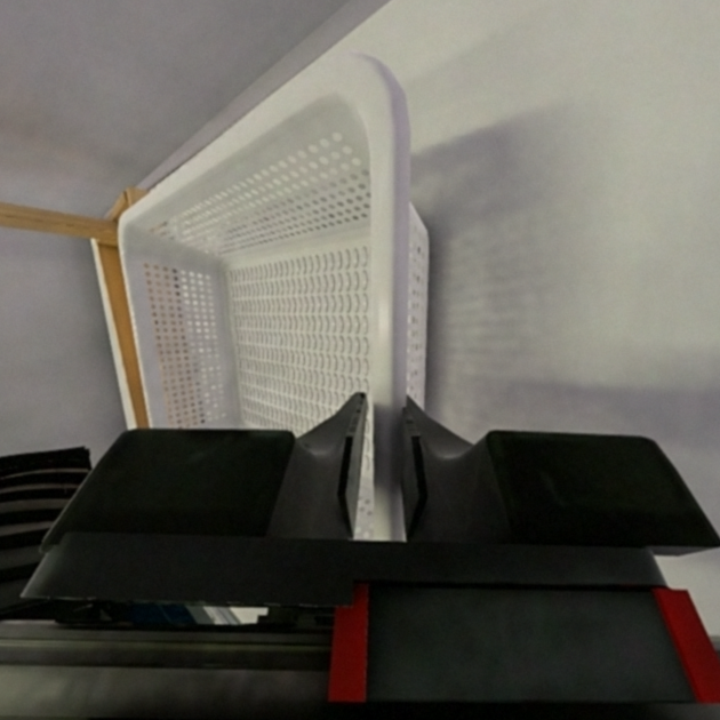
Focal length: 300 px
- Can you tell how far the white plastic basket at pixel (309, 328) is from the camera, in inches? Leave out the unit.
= 11.3
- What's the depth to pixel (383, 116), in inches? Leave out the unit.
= 4.2
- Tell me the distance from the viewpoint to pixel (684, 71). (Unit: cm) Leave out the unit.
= 11.6
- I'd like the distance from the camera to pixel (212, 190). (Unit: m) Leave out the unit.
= 0.216
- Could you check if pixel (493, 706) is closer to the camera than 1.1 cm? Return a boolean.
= False
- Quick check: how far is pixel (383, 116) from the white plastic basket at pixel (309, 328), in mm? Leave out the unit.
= 196
